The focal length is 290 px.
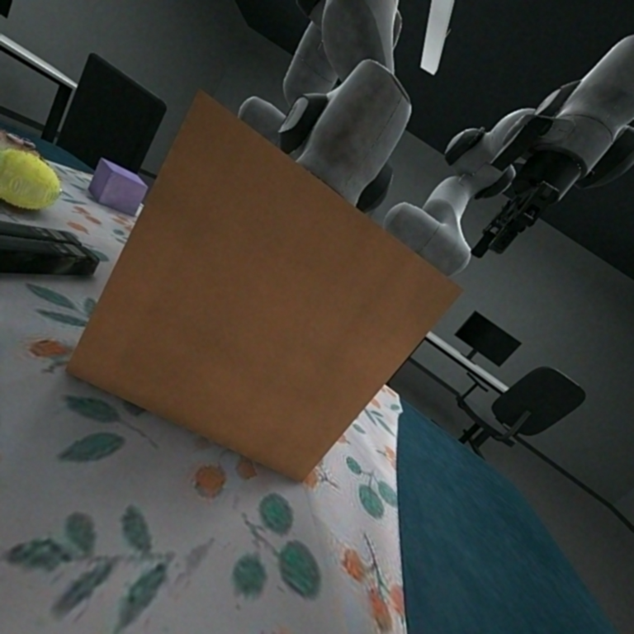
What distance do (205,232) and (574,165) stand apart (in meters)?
0.521

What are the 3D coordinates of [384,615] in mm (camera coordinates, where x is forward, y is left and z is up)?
(211, -49, -219)

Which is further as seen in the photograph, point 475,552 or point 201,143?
point 475,552

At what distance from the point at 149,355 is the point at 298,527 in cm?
17.9

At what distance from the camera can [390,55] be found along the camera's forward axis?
442 mm

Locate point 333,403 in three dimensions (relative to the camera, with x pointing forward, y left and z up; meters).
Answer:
(0.243, -0.014, -0.073)

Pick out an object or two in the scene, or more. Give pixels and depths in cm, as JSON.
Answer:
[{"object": "black folded stand", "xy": [30, 253], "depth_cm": 27.2}, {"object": "purple cube", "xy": [110, 182], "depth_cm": 54.4}, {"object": "yellow green tennis ball", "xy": [26, 172], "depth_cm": 35.0}]

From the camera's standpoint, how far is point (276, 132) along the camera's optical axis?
77.3cm

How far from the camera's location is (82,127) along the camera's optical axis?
1303 millimetres

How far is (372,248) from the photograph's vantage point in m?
0.203

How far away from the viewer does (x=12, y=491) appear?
0.149 m

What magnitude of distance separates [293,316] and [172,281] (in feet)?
0.291

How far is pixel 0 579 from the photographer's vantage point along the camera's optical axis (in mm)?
124

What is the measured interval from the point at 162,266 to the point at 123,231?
408mm

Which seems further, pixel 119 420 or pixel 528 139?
pixel 528 139

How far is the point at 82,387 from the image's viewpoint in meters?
0.219

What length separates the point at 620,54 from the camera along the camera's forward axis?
39.0cm

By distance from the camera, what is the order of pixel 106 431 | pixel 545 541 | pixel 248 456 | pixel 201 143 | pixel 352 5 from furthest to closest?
pixel 545 541, pixel 352 5, pixel 248 456, pixel 106 431, pixel 201 143
